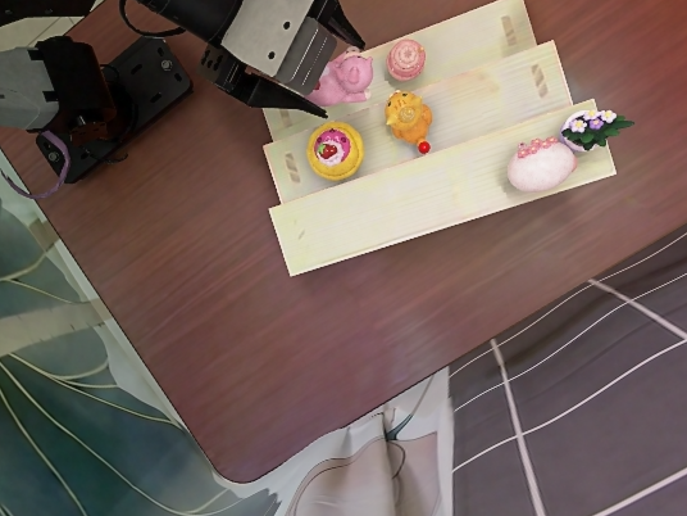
What is the depth value of point <628, 243>?
66.0 cm
depth of the tall pink toy near <401, 57>
55.7 cm
Farther one, the yellow toy near <328, 161> or point <251, 252>?
point <251, 252>
Am I right that point <189, 426> is closer to the camera than point <678, 127>, or not?
nope
Which is further into the scene, point <280, 41> or point <201, 313>?
point <201, 313>
